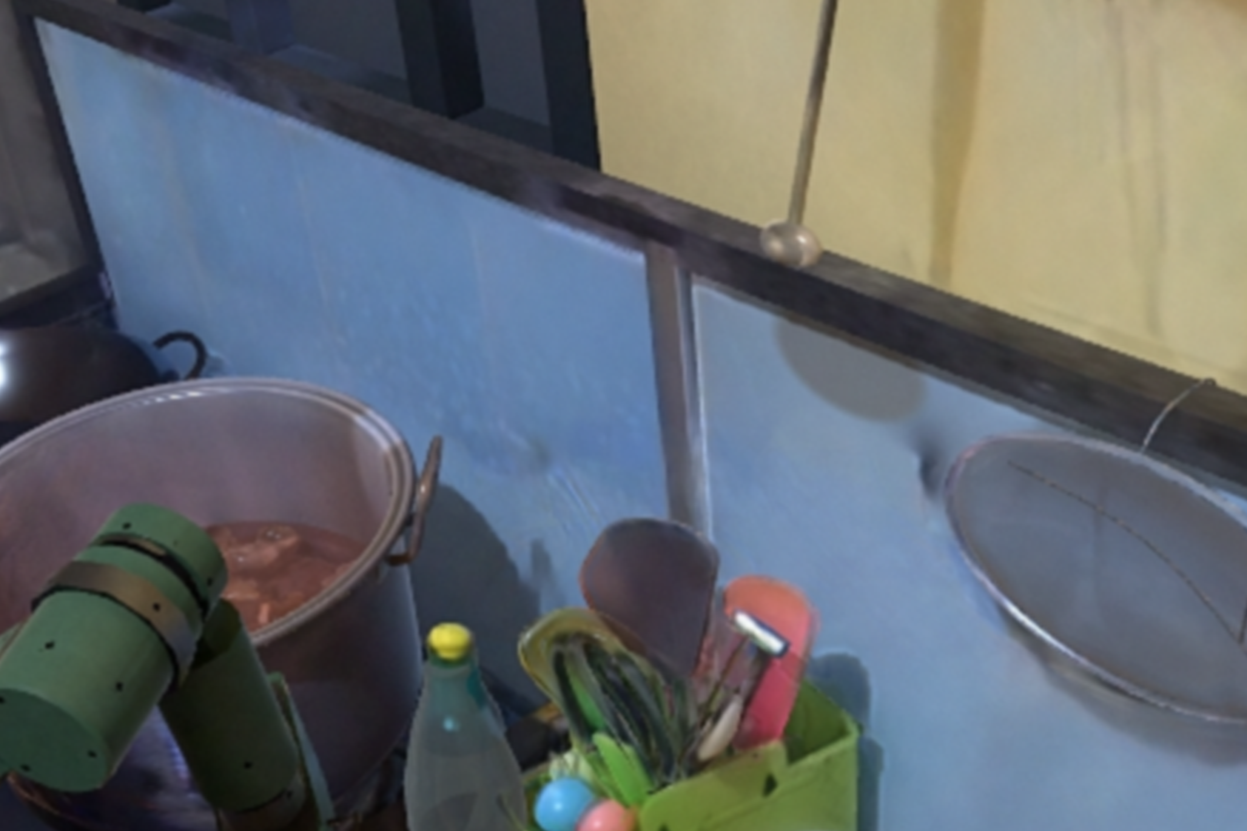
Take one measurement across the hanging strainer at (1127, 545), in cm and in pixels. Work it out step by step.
Actual size ~ 12.7 cm
Endpoints: (1070, 432), (1215, 719)
Apparent size = sqrt((1215 - 1070)**2 + (719 - 432)**2) = 322 px
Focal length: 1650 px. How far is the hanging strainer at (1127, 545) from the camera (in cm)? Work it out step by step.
Distance = focal length * actual size / apparent size = 1650 * 12.7 / 322 = 65.1 cm
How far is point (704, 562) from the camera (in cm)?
84.6
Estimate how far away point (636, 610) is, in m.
0.853
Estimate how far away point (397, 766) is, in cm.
105.3
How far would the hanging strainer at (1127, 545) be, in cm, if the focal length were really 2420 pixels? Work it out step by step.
Distance = focal length * actual size / apparent size = 2420 * 12.7 / 322 = 95.4 cm
